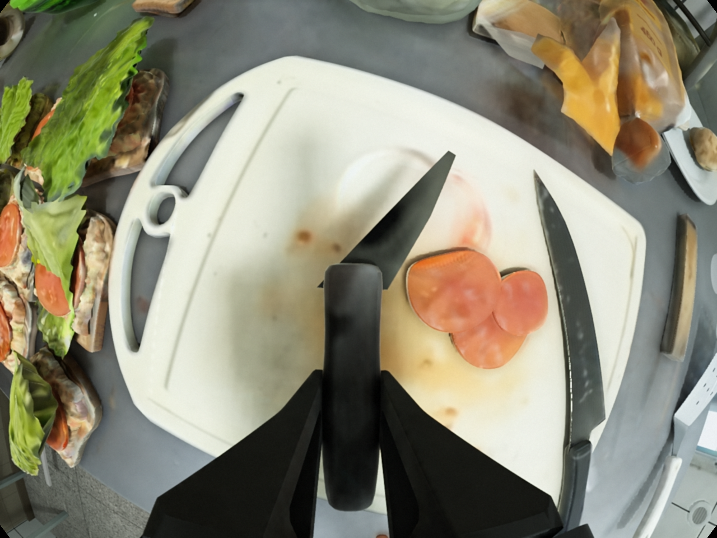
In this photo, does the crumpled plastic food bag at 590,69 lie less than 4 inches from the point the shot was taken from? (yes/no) no
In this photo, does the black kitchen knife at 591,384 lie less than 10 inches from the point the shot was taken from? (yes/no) yes
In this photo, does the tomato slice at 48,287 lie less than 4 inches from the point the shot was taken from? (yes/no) no
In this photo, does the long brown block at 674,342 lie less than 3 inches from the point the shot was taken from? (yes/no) no
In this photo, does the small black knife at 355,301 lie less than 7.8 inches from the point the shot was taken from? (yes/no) yes
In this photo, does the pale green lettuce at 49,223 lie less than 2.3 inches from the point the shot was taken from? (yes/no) no
